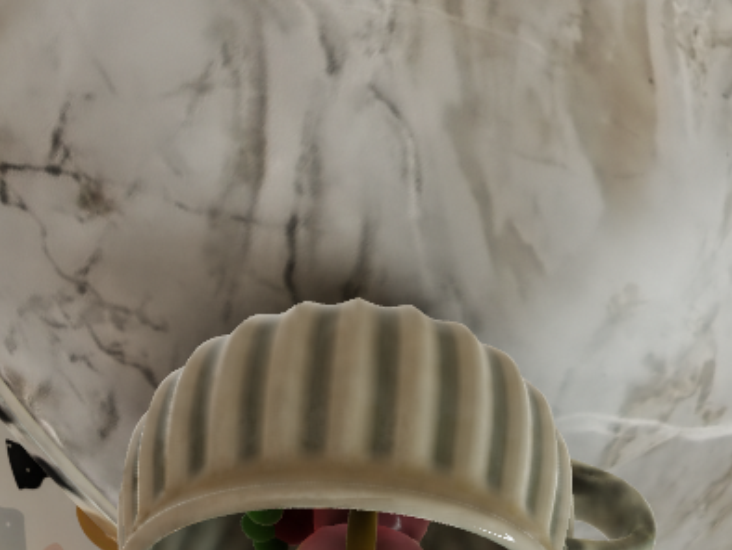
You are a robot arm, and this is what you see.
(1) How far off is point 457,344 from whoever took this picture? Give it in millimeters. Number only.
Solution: 93
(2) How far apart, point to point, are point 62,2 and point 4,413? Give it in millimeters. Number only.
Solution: 190
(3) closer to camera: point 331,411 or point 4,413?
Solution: point 331,411
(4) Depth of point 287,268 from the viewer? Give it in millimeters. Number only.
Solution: 129
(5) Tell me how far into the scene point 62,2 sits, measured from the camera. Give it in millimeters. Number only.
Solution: 108
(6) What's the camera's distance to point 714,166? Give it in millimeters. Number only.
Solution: 118
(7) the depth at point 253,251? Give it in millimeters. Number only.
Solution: 128
